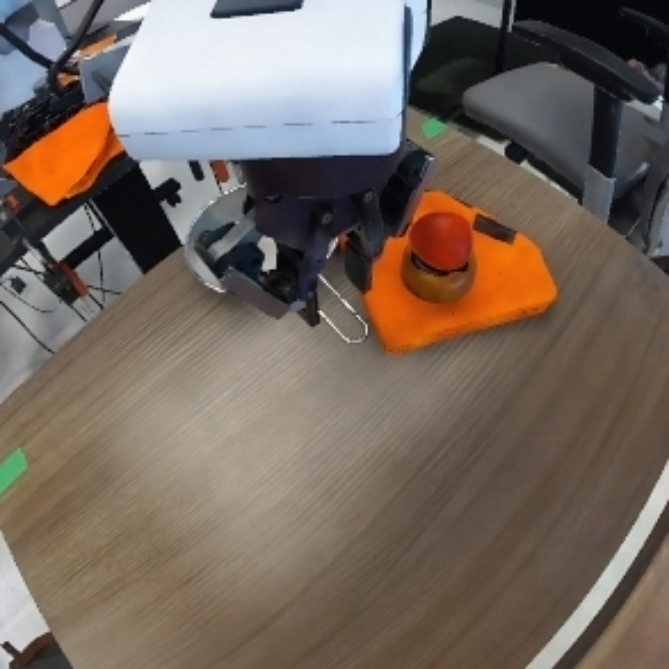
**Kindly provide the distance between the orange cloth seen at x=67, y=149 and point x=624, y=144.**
1.043m

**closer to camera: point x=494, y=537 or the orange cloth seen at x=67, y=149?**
Point x=494, y=537

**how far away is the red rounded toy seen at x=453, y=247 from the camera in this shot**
0.270m

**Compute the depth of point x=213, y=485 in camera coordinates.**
0.266m

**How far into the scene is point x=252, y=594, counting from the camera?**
0.229m

